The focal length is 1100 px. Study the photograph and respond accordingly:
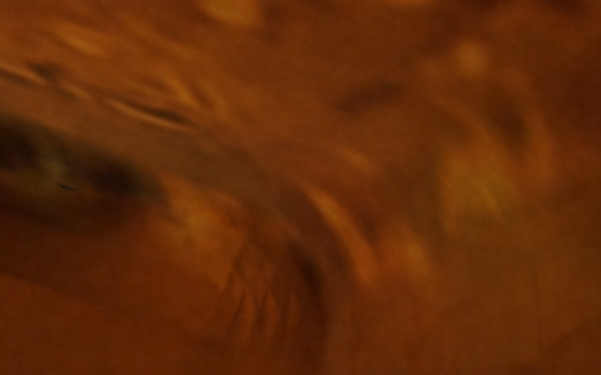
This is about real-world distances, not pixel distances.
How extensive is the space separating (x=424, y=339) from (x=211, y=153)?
6.0cm

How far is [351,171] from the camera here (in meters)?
0.21

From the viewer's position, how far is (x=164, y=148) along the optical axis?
243mm

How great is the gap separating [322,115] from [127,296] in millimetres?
115

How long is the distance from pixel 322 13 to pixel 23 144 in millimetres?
136

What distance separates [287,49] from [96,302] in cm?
14.0

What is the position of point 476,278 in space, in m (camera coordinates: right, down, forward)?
(0.032, 0.017, 0.202)

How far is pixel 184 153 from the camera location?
0.795ft

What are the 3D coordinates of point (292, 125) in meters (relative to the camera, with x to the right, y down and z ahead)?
(-0.002, -0.011, 0.203)

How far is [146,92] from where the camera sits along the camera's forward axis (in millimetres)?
209

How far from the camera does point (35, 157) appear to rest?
271 mm

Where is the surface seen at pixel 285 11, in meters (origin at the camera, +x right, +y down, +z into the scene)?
(-0.002, -0.025, 0.155)

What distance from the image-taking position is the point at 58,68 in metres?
0.21

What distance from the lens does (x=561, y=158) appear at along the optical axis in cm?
16.0

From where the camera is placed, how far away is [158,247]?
0.940ft

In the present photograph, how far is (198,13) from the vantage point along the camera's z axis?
0.17m

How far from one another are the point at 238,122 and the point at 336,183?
27 mm
